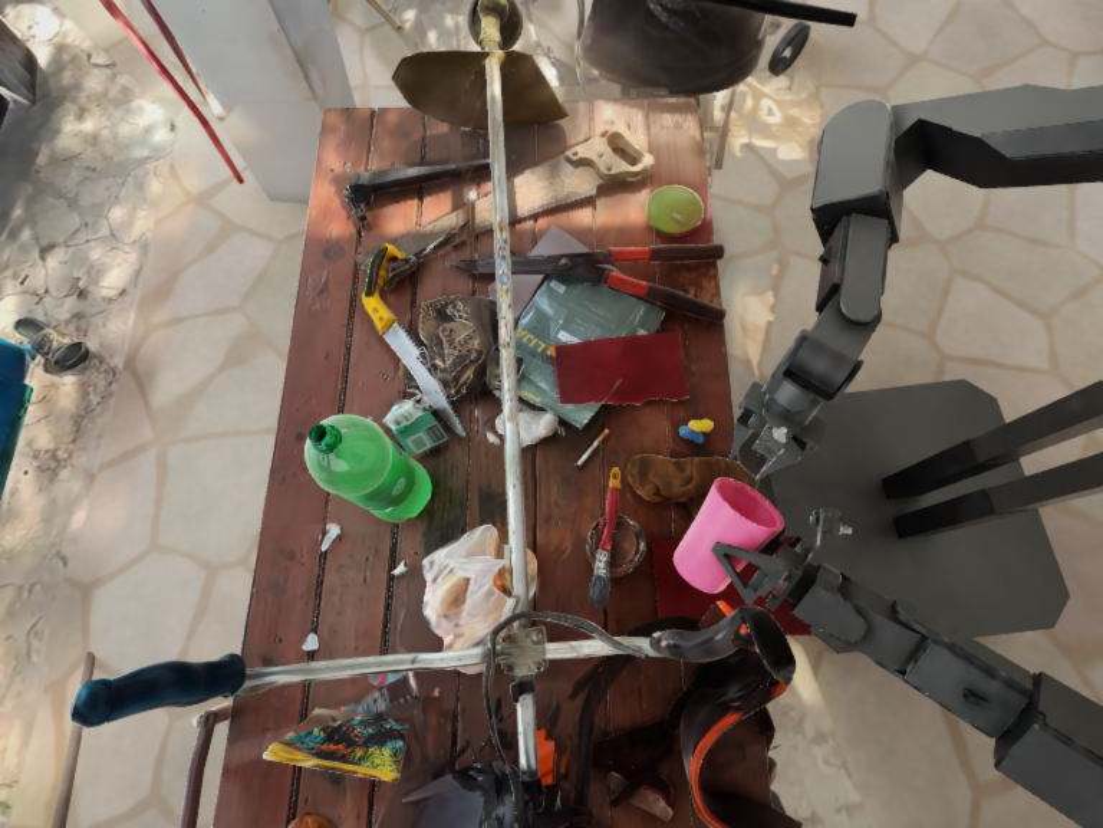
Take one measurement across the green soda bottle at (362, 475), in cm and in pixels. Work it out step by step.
Actual size ≈ 9.1 cm
Edges: (342, 497), (393, 442)
Size in pixels = √((393 − 342)² + (497 − 442)²) = 75 px
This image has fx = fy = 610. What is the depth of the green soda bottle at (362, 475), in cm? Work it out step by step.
Depth = focal length × actual size ÷ size in pixels = 610 × 9.1 ÷ 75 = 74.0 cm
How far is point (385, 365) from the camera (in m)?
1.060
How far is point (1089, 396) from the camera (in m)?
0.880
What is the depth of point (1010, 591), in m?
1.384
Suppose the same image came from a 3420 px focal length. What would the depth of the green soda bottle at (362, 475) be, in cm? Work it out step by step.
Depth = focal length × actual size ÷ size in pixels = 3420 × 9.1 ÷ 75 = 415.0 cm
